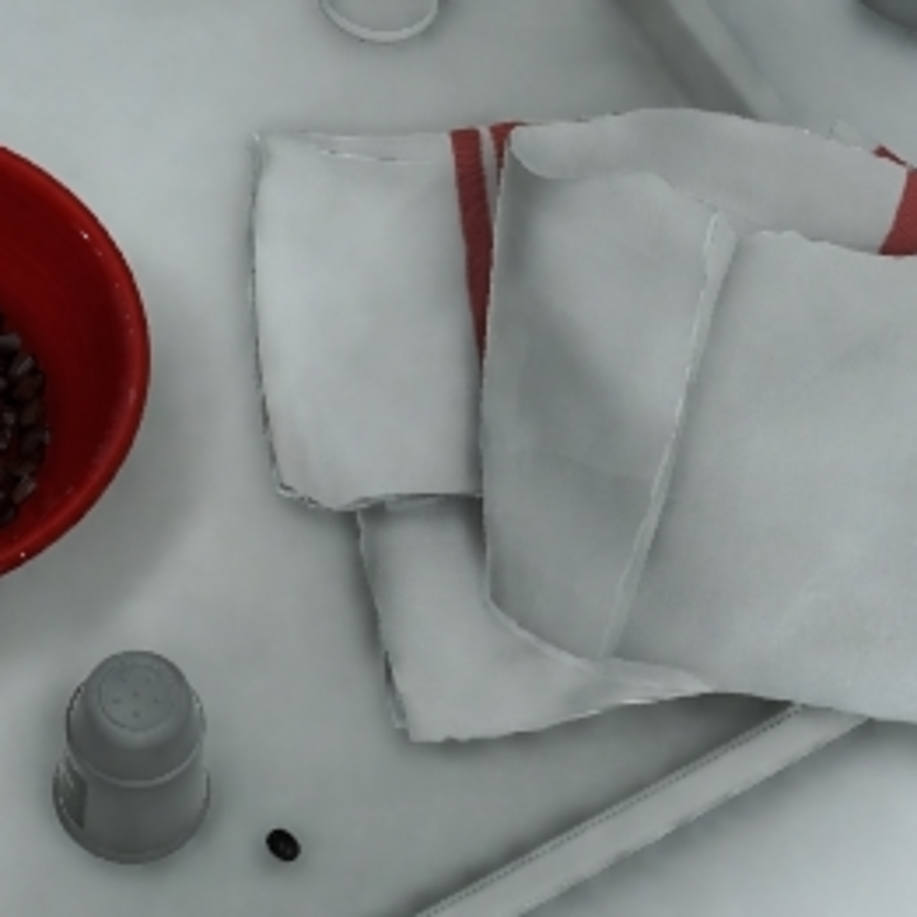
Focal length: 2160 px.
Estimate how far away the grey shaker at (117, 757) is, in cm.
57.7
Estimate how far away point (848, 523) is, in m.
0.656
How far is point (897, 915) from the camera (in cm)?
67.0
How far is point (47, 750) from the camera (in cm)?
63.0
